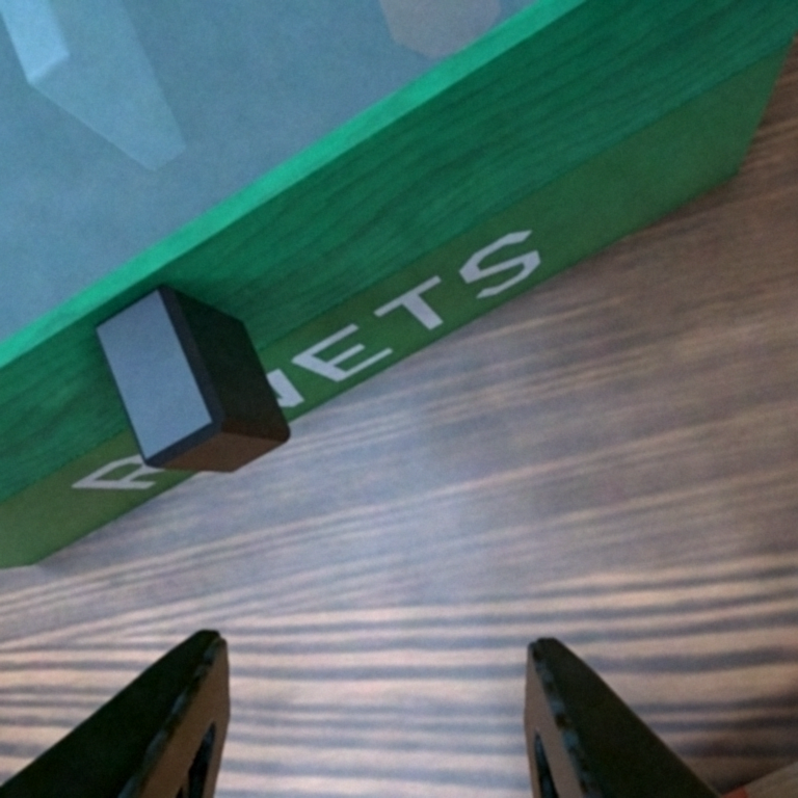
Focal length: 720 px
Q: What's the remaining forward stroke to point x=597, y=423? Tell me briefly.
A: Still 82 mm.
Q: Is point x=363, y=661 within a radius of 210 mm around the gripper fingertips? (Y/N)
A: Y
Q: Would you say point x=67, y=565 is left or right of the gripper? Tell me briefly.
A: I'm going with left.
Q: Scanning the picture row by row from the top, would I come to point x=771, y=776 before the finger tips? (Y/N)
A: N.
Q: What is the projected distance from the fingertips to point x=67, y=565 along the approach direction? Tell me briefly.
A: About 96 mm, forward only.
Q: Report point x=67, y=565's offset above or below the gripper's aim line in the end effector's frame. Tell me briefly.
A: Move 56 mm down.
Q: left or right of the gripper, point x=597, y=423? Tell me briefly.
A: right
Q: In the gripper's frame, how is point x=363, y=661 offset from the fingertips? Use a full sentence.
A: It's 7 mm to the left, 61 mm down and 65 mm forward.
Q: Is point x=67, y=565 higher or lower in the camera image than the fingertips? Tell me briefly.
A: In the camera image, point x=67, y=565 appears higher than the fingertips.
